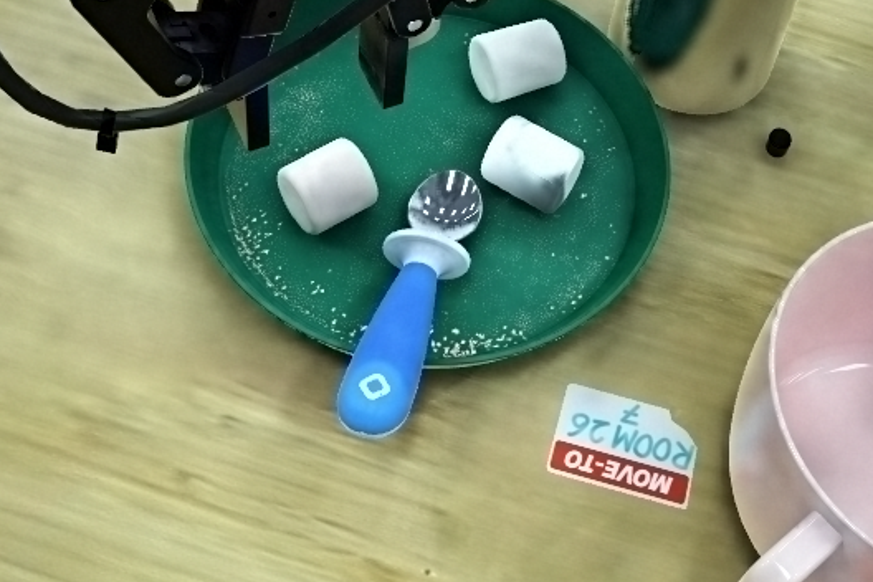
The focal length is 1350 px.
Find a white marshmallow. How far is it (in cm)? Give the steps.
Position in the image: (528, 147)
Opposite edges: (491, 141), (573, 186)
Apparent size = √((573 − 491)² + (186 − 141)²) = 94 px
True size ≈ 3.8 cm
Distance from the camera = focal length × true size ÷ apparent size = 1350 × 3.8 ÷ 94 = 54.6 cm
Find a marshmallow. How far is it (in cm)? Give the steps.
Position in the image: (496, 60)
Opposite edges: (471, 72), (563, 48)
Apparent size = √((563 − 471)² + (72 − 48)²) = 95 px
True size ≈ 3.9 cm
Distance from the camera = focal length × true size ÷ apparent size = 1350 × 3.9 ÷ 95 = 55.4 cm
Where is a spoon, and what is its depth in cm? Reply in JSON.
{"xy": [366, 404], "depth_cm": 43.0}
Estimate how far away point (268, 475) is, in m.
0.46
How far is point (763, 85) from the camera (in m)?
0.57
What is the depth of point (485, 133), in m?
0.54
